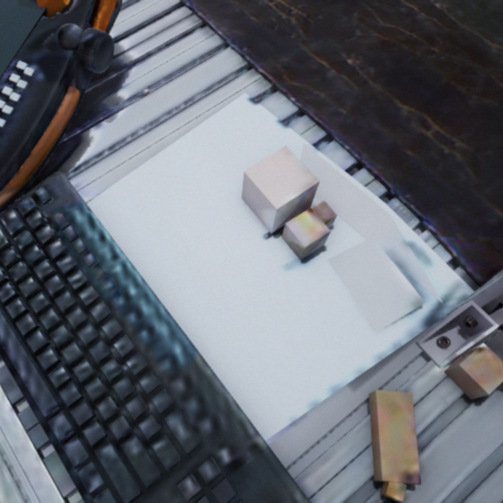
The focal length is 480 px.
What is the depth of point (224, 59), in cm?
58.1
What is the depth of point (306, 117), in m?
0.540
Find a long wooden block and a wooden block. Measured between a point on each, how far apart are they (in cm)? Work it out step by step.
Long wooden block: at (393, 465), depth ≈ 37.2 cm
Wooden block: at (478, 363), depth ≈ 39.3 cm
Gap across the image ≈ 10.7 cm
Depth gap = 39.3 − 37.2 = 2.1 cm
Straight-line distance = √(gap across the image² + depth gap²) = √(10.7² + 2.1²) = 10.9 cm
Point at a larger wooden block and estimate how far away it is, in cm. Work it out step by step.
Location: (288, 188)
Edge pixels: (249, 207), (308, 168)
Apparent size = √((308 − 249)² + (207 − 168)²) = 71 px
Real size ≈ 6.9 cm
Distance from the camera = focal length × real size / apparent size = 480 × 6.9 / 71 = 46.6 cm
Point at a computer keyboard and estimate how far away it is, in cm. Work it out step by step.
Location: (53, 306)
Edge pixels: (48, 437), (185, 335)
Apparent size = √((185 − 48)² + (437 − 335)²) = 171 px
Real size ≈ 14.1 cm
Distance from the camera = focal length × real size / apparent size = 480 × 14.1 / 171 = 39.6 cm
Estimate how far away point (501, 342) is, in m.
0.429
